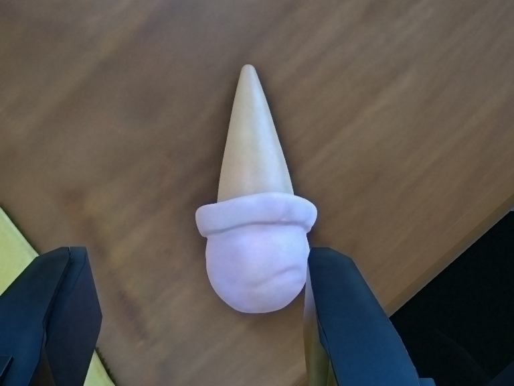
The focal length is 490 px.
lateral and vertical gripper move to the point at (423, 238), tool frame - Right: 8.0 cm, down: 2.9 cm.
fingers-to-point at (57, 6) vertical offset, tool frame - Up: 5.1 cm.
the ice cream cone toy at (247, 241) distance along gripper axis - 2.6 cm.
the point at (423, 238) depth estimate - 19.3 cm.
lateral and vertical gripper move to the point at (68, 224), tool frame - Left: 5.9 cm, down: 2.2 cm.
